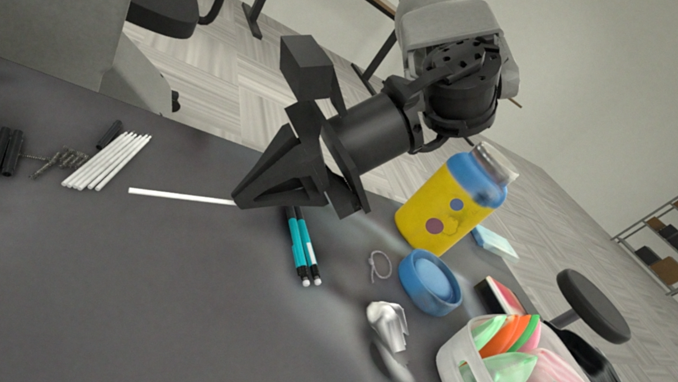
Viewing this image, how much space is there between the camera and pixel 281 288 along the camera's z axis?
34.7 centimetres

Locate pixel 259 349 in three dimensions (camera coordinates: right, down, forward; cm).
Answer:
(-6.6, 13.3, 28.9)

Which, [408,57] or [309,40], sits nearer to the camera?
[309,40]

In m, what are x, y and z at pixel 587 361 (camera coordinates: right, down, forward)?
(0.367, 0.251, 0.517)

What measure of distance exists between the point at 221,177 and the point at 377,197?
0.944 ft

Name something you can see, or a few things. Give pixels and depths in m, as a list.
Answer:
- light blue book (492, 242): 0.731 m
- crumpled white tissue (382, 315): 0.373 m
- pale green packet (496, 323): 0.355 m
- yellow water bottle (454, 205): 0.506 m
- white basket (449, 358): 0.375 m
- white ink refill (164, 194): 0.263 m

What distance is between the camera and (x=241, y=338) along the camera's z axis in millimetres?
287

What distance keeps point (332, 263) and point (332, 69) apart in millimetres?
259

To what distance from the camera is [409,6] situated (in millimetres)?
453

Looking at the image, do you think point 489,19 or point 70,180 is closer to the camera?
point 70,180

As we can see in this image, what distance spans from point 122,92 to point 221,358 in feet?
2.32

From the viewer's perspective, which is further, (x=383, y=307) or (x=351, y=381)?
(x=383, y=307)

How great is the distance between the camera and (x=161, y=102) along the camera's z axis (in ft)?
2.79

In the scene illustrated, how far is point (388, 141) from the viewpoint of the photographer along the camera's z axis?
11.16 inches

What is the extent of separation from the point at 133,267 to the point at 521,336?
0.41 meters

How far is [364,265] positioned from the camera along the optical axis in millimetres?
452

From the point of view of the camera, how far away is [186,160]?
1.308 feet

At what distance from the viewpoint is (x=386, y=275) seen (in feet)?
1.53
